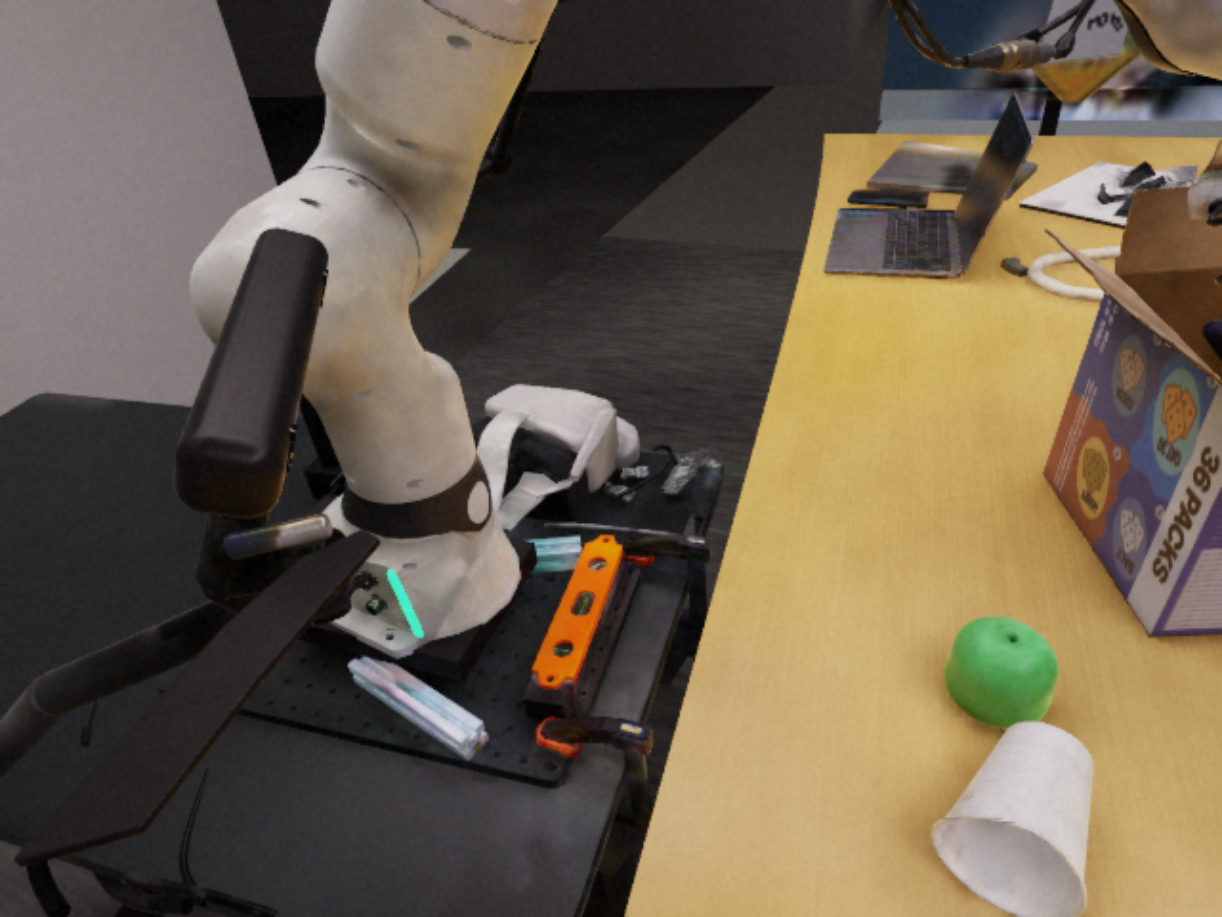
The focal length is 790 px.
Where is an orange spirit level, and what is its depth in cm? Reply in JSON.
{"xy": [573, 652], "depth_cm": 69.9}
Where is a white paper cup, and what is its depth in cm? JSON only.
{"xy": [1035, 809], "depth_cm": 49.7}
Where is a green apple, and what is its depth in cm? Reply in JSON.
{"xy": [993, 650], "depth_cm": 61.3}
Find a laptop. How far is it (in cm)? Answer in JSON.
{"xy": [883, 253], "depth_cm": 139.8}
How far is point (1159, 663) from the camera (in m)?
0.67
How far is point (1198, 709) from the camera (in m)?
0.63
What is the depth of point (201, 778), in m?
0.68
